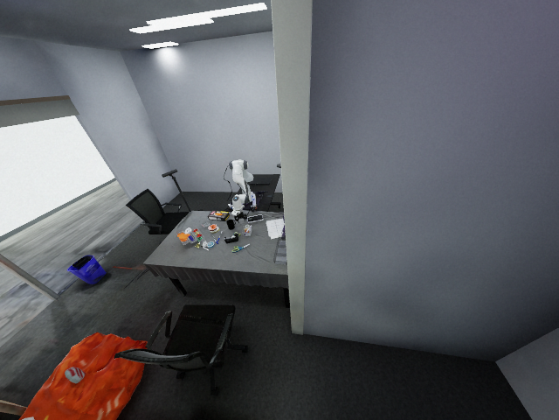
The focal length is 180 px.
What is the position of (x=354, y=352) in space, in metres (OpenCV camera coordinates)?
(0.706, 1.342, 1.726)

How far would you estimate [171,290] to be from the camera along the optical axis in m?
2.400

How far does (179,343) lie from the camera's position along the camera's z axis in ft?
4.874

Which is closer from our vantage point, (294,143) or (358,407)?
(294,143)

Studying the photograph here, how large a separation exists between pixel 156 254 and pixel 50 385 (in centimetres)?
115.0

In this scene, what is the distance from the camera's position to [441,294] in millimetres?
1192

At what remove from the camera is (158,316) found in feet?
7.001

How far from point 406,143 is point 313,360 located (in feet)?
6.358

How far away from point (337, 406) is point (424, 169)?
6.131 feet

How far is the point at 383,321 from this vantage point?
4.923ft

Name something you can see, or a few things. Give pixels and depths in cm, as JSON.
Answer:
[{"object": "chair", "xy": [191, 343], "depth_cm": 148.1}]

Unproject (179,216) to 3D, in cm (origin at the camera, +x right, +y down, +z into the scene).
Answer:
(-162.1, 10.6, 295.7)

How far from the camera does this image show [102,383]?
4.656 feet

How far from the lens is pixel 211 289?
2.368 metres

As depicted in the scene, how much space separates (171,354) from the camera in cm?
142.8

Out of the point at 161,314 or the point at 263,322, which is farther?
the point at 161,314

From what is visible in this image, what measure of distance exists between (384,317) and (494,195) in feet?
3.759
